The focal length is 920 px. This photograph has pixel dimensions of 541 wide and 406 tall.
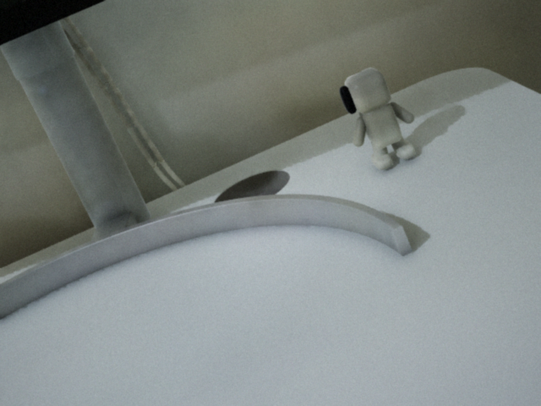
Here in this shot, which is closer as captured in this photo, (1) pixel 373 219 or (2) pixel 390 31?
(1) pixel 373 219

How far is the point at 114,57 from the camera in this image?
0.783m

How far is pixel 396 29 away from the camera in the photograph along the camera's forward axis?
0.817 meters

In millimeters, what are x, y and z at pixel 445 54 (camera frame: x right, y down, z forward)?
(158, -134, 833)

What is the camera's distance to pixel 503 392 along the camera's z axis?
1.299ft

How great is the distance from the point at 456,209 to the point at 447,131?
5.12 inches

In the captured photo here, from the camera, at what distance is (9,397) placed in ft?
1.873

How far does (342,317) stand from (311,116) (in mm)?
356

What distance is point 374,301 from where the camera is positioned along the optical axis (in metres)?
0.504

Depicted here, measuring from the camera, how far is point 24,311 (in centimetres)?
68.7

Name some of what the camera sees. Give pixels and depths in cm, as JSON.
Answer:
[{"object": "desk toy", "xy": [380, 117], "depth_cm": 64.5}, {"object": "monitor", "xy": [60, 85], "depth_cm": 68.4}]

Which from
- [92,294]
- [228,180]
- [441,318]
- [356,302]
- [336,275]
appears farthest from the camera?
[228,180]

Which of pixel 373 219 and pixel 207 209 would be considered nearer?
pixel 373 219

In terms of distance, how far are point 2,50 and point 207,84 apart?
0.190 metres

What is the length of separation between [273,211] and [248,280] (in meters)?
0.070

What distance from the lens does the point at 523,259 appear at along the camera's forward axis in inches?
19.05

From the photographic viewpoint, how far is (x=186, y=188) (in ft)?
2.606

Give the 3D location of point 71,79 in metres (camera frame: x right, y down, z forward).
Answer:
(-0.149, -0.092, 0.688)
